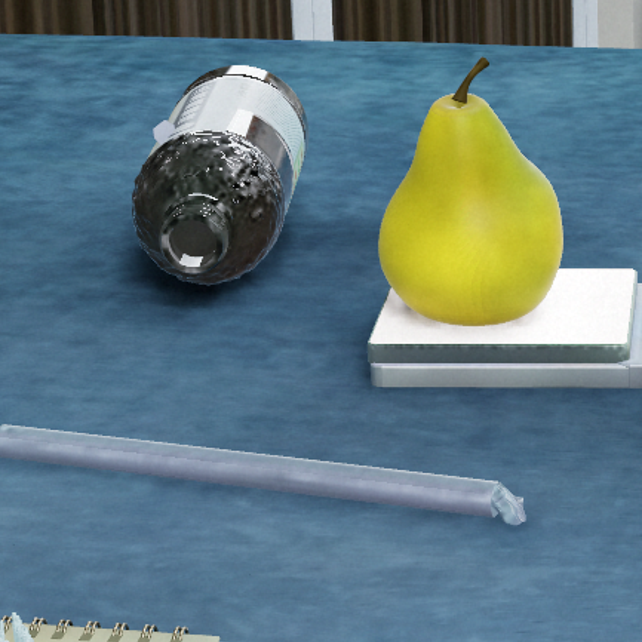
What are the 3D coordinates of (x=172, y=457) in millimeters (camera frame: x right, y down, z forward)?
(-52, 48, 995)

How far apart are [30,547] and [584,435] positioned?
0.210m

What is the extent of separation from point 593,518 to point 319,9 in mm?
1525

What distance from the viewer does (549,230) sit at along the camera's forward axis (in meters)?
1.087

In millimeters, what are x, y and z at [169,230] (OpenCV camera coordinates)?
(-62, -37, 1169)

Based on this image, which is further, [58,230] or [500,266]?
[58,230]

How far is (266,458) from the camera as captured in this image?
983mm

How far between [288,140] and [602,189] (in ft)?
0.554

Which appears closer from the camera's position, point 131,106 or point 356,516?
point 356,516

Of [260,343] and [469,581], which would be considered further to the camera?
[260,343]

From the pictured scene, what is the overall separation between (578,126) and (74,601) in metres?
0.642

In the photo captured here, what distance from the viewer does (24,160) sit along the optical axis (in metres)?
1.455

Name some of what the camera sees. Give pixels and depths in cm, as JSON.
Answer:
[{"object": "dark brown bottle", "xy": [215, 194], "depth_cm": 118.8}, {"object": "yellow pear", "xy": [448, 242], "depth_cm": 107.3}, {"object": "wrapped straw", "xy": [405, 482], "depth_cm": 96.0}]

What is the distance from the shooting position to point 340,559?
3.024ft

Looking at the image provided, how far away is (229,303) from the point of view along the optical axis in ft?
3.929

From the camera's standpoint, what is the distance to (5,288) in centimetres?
123.5

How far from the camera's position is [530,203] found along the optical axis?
1.082 meters

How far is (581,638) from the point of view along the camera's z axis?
2.801 feet
